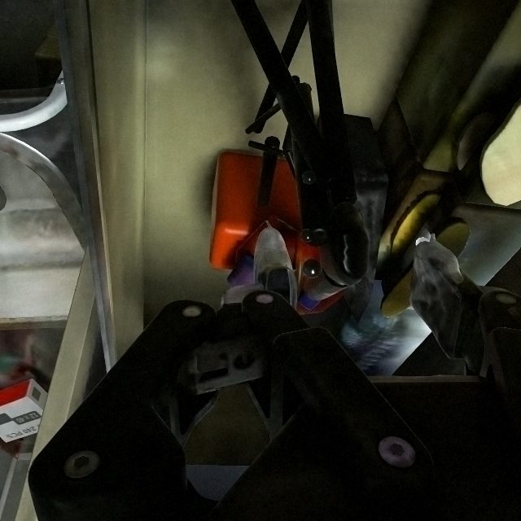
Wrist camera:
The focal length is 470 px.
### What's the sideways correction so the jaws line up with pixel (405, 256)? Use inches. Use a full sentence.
The TCP must translate sideways to align with pixel (405, 256), by 3.5 in right.

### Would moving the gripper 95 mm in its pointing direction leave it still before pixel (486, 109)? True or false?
True.

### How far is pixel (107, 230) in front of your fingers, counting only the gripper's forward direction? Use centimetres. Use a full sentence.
The fingertips would draw level with pixel (107, 230) after a forward move of 7.4 cm.

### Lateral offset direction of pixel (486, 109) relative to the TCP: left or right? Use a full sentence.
Pixel (486, 109) lies to the gripper's right.

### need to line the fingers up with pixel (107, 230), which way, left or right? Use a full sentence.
To center on pixel (107, 230), the arm must translate left.

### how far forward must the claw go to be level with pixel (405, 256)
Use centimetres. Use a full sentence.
Projected onto the approach axis, the distance from the fingertips to pixel (405, 256) comes to 17.8 cm.

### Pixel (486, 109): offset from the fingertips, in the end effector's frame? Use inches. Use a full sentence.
Measured from the fingertips in the end effector's frame, pixel (486, 109) lies 4.3 in right, 1.4 in up and 5.2 in forward.

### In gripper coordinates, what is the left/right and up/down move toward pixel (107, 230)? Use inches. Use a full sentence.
In the end effector's frame, pointing the fingers straight at pixel (107, 230) calls for a shift of 4.4 in left and 0.8 in down.

